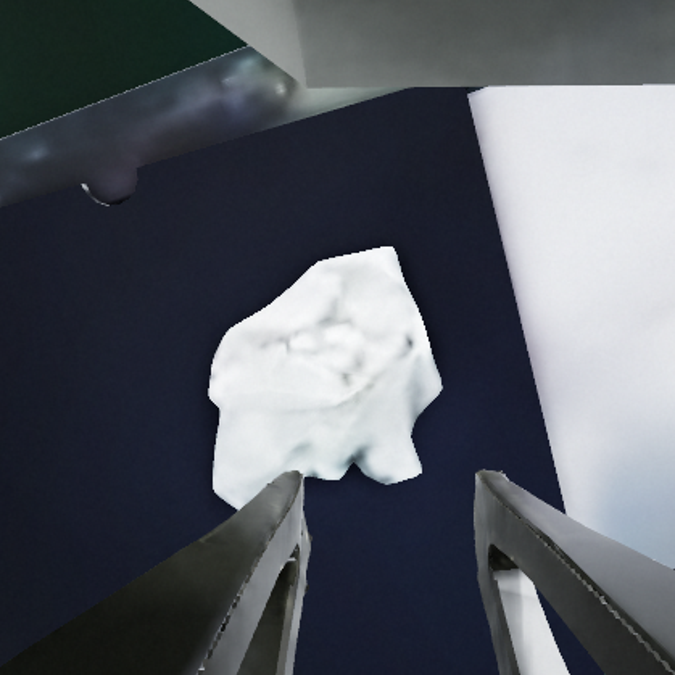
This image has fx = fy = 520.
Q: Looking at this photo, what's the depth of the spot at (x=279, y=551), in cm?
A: 7.6 cm
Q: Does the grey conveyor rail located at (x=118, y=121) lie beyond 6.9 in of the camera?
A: yes
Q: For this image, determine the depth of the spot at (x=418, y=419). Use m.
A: 0.293 m
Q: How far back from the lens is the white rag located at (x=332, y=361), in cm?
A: 27.9 cm
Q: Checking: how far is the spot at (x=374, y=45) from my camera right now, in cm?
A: 1.7 cm
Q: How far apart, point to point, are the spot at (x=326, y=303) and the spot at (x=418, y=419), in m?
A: 0.084 m
